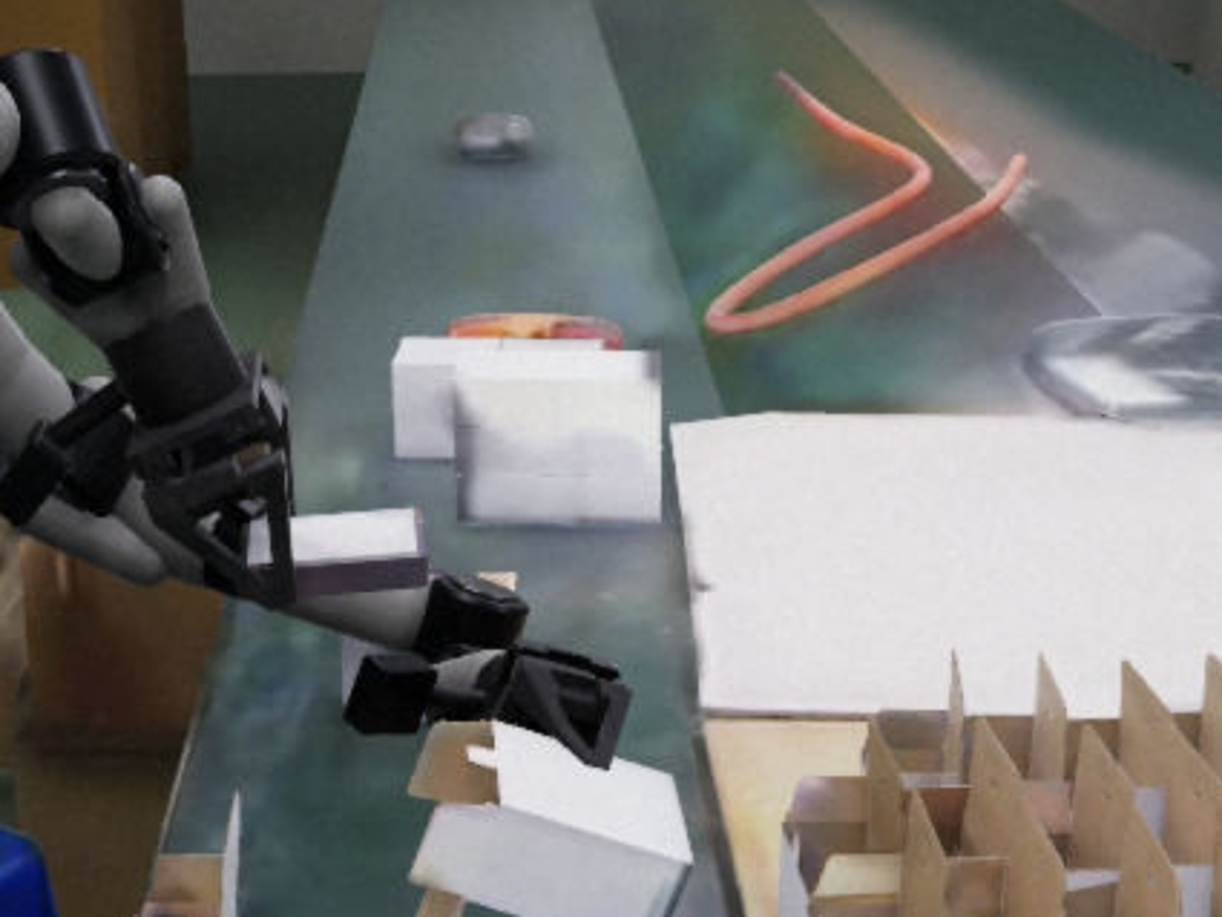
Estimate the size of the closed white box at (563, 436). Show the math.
Real span ≈ 19.3 cm
Endpoints: (455, 436), (661, 436)
Span in pixels = 661 - 455 = 206 px
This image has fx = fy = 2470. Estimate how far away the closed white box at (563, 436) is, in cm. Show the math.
Depth = focal length · real span / span in pixels = 2470 · 19.3 / 206 = 231.4 cm
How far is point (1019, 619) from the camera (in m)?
2.084
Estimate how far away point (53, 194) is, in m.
1.064
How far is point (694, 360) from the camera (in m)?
2.885
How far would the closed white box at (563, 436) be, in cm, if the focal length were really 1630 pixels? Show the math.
Depth = focal length · real span / span in pixels = 1630 · 19.3 / 206 = 152.7 cm
